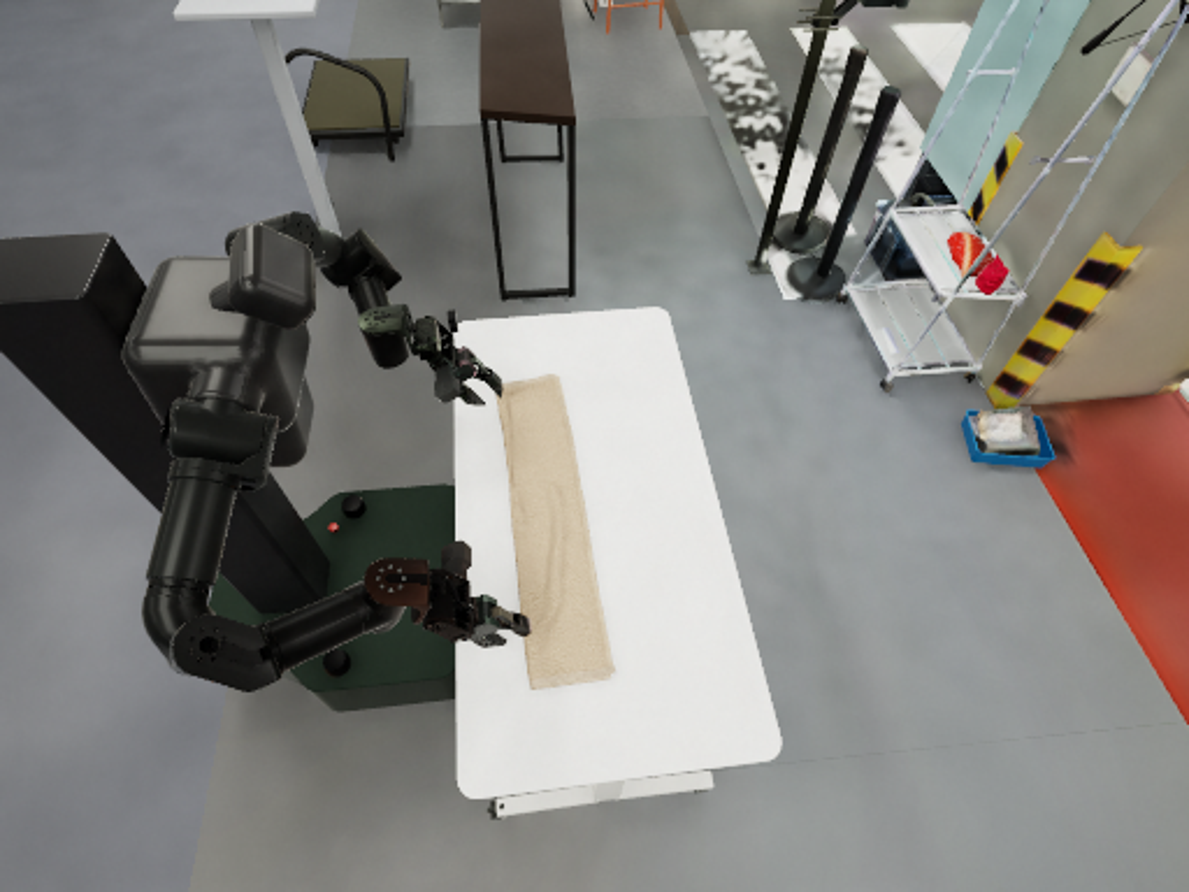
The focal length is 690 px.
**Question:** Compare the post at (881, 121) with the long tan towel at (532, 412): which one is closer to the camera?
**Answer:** the long tan towel

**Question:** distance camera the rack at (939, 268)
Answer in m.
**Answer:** 2.59 m

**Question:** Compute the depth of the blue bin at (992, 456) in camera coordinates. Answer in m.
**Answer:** 2.59 m

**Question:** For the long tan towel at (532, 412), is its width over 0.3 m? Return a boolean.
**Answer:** false

